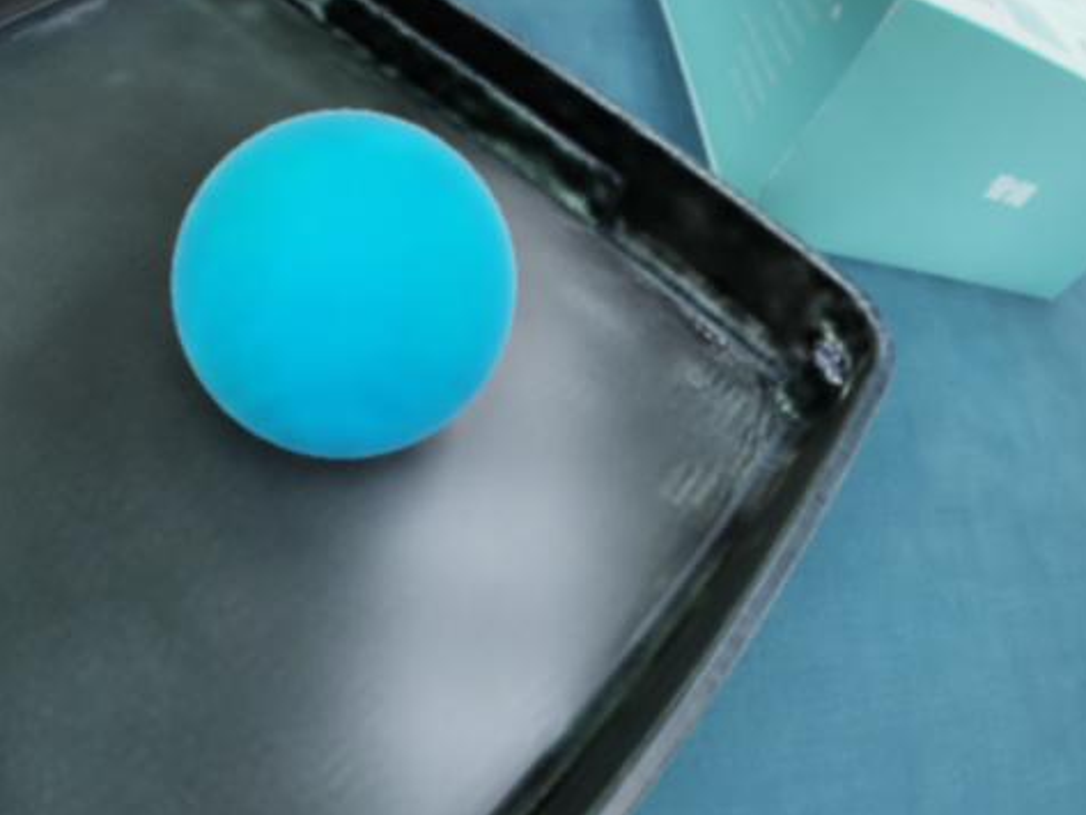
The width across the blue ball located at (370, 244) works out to 59 millimetres.
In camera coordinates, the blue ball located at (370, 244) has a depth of 107 millimetres.
